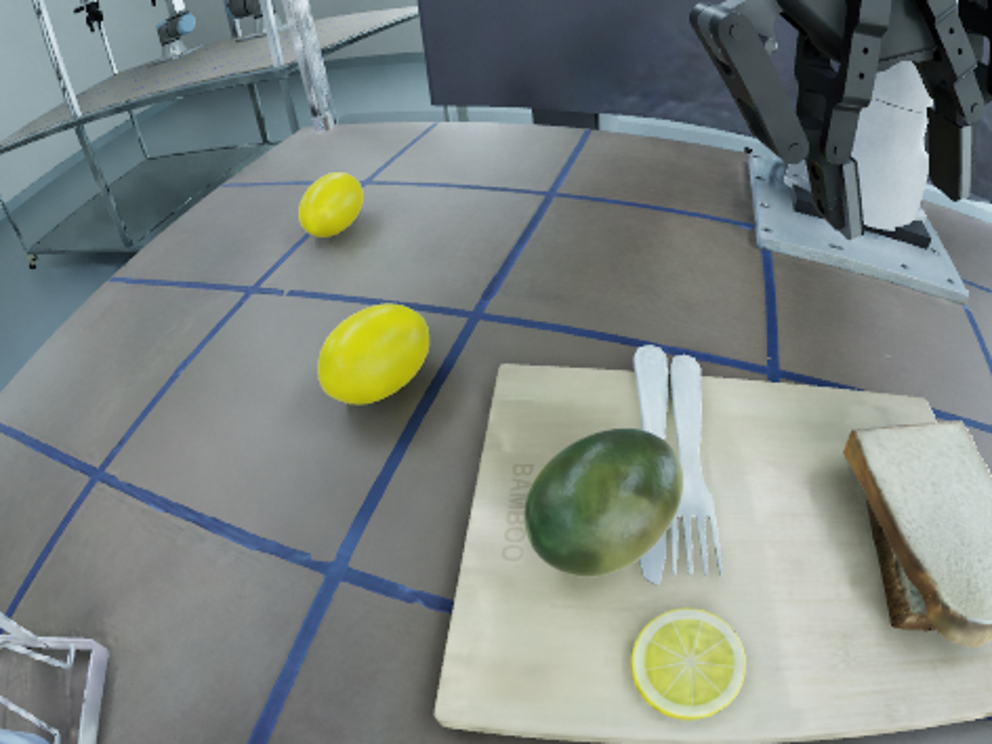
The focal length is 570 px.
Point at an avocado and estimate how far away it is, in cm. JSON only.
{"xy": [574, 503], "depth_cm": 24.4}
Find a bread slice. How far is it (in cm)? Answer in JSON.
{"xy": [942, 553], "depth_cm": 23.9}
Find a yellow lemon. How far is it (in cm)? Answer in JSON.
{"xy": [341, 204], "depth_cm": 52.7}
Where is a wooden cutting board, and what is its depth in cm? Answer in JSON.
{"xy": [505, 642], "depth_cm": 26.5}
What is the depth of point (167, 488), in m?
0.358
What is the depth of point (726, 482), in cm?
31.7
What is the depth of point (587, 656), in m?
0.258
